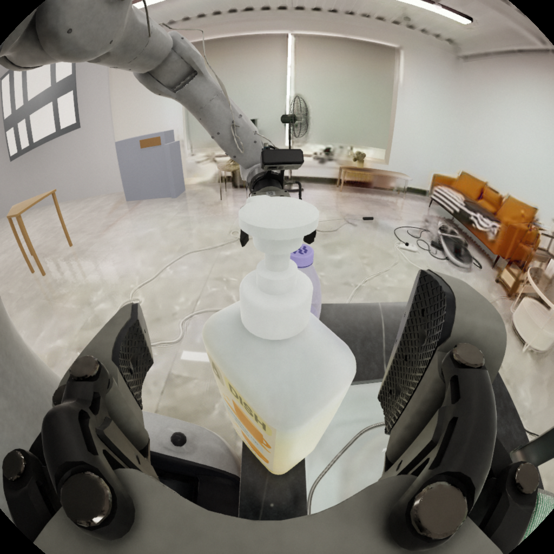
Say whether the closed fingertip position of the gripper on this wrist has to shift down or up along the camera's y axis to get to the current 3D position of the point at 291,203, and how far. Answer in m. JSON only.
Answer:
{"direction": "up", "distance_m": 0.044}

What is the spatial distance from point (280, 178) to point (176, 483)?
0.901 metres

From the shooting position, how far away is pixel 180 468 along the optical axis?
0.560 metres

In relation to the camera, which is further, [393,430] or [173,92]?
[173,92]

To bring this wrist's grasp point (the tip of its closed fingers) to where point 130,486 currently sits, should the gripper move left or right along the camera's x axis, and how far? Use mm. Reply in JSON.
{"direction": "left", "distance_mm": 19}

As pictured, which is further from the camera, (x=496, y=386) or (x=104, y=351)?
(x=496, y=386)

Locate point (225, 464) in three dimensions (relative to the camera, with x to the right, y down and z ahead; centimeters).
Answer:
(-14.9, 54.2, 56.7)

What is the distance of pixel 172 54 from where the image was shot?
0.886 feet

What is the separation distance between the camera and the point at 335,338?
0.138 m

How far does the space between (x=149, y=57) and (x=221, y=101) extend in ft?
0.600

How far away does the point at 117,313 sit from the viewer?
75 millimetres

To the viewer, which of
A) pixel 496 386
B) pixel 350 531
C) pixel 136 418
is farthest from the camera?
pixel 496 386

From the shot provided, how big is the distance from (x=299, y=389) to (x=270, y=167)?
36.7 centimetres

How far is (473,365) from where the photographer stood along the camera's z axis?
0.035m

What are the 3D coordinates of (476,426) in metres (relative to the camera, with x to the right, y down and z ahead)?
(0.029, 0.022, 0.023)

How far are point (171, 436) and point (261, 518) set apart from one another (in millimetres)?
507

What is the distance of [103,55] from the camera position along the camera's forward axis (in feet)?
0.508

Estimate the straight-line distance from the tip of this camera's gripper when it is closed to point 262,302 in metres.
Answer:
0.014

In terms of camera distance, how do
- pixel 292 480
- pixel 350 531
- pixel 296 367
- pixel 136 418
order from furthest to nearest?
pixel 292 480 > pixel 296 367 > pixel 136 418 > pixel 350 531

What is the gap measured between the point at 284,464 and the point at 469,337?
0.217 metres

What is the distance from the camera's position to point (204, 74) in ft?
1.107

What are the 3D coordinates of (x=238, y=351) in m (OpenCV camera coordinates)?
(-0.021, 0.041, 0.132)

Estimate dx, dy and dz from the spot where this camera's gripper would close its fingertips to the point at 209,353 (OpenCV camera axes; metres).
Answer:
(-0.045, 0.041, 0.062)

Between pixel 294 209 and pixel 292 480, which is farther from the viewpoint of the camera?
pixel 292 480

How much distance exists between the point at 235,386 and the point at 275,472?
17.8 centimetres

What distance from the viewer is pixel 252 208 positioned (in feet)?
0.324

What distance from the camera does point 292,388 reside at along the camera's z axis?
0.379ft
